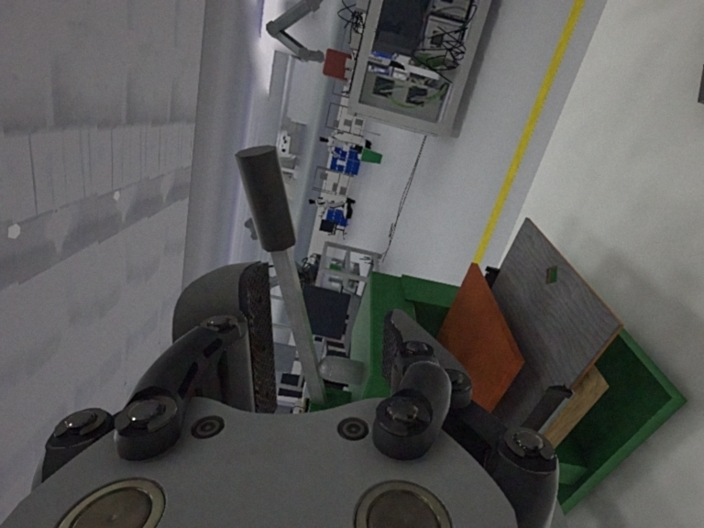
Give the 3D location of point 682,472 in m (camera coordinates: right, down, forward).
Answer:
(0.200, 0.126, 0.224)

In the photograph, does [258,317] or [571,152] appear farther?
[571,152]

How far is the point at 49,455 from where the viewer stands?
68 millimetres

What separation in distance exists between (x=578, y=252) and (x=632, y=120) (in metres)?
0.12

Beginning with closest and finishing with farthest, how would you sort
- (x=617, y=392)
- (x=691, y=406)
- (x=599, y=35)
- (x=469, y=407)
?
1. (x=469, y=407)
2. (x=691, y=406)
3. (x=617, y=392)
4. (x=599, y=35)

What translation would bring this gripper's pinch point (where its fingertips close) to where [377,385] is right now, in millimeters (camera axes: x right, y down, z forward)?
(28, 69, 135)

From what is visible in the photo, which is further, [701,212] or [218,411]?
[701,212]

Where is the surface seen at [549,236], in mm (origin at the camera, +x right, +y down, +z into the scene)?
(218, -30, 410)

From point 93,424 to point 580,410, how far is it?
243mm

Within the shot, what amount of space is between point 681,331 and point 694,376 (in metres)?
0.03

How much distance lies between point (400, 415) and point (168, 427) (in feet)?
0.12

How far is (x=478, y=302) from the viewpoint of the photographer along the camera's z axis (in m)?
0.29

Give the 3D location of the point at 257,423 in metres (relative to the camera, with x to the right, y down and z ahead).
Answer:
(-0.017, 0.029, 0.067)

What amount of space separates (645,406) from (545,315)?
0.08m

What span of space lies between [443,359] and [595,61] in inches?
17.49

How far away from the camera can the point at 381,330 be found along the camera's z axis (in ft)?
1.07

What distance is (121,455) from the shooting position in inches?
2.29

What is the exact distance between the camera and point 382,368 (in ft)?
0.43

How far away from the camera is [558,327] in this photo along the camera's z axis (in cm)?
24.0

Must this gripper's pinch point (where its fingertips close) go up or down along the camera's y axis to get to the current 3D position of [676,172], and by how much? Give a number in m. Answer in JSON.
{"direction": "up", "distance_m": 0.090}

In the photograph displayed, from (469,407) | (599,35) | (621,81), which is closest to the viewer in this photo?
(469,407)

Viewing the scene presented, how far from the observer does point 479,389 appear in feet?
0.86

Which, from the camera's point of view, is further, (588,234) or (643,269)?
(588,234)

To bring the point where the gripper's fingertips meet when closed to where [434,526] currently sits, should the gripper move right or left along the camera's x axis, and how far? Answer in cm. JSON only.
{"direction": "right", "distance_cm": 1.9}

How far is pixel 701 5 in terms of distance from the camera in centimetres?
28.1

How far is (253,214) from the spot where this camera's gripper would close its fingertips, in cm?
11.9

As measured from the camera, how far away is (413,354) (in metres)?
0.09
